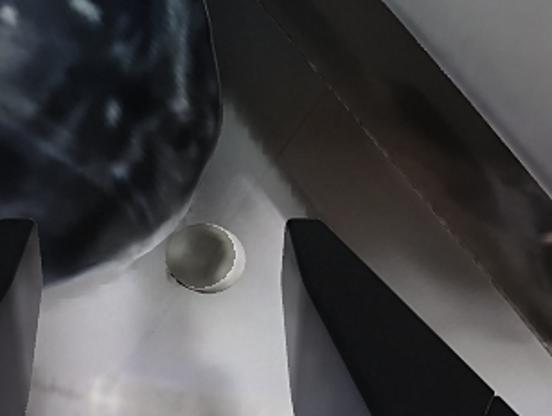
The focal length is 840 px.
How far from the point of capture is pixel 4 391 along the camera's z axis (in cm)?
8.4

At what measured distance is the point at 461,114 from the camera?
0.600ft

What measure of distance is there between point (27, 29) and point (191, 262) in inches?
2.08

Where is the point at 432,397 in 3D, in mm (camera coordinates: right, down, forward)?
(12, 15, 71)

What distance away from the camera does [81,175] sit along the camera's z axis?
0.147 meters

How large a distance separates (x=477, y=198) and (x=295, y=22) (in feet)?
0.183

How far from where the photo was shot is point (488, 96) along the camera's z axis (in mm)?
109

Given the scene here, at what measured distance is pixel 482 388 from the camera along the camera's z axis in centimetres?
7.2

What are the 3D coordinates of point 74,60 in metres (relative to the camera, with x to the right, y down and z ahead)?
(-0.037, -0.027, 0.149)

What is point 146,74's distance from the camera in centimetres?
15.7

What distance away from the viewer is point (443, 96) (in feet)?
0.606

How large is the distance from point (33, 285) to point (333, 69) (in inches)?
4.18

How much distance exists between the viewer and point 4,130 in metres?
0.138
